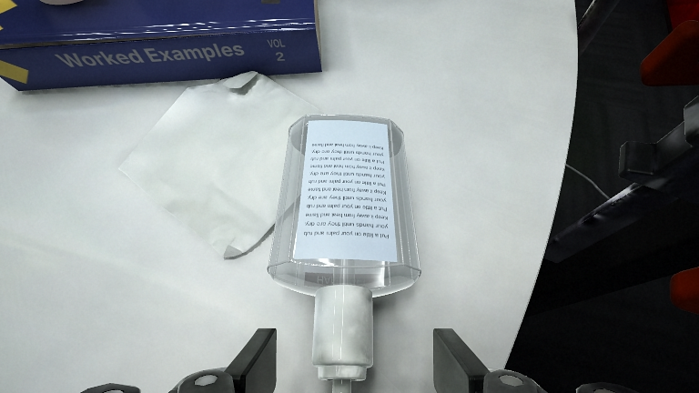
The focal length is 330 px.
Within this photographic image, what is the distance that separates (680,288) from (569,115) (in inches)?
5.30

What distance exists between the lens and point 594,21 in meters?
0.287

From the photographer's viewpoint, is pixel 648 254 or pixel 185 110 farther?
pixel 648 254

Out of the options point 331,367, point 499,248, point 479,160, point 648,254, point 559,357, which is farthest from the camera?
point 559,357

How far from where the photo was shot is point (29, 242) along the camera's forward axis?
0.203m

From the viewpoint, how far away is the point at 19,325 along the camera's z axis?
0.180 meters

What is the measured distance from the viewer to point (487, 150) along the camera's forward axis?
0.233 metres

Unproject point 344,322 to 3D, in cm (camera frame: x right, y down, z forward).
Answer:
(-0.2, 5.4, 14.0)

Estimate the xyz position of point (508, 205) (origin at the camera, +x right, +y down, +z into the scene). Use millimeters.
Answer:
(103, 6, 213)

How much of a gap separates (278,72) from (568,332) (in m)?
0.976

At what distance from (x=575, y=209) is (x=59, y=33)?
1212mm

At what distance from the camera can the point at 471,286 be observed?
0.189m

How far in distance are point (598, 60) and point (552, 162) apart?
149.7cm

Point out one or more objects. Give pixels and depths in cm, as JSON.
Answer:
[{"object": "white napkin", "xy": [190, 149], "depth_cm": 23.3}, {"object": "clear hand sanitizer bottle", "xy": [369, 215], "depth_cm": 16.1}]

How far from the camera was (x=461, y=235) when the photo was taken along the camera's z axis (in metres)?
0.203

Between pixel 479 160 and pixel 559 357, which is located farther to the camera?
pixel 559 357

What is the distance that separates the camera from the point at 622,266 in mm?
361

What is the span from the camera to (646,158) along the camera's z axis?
151 millimetres
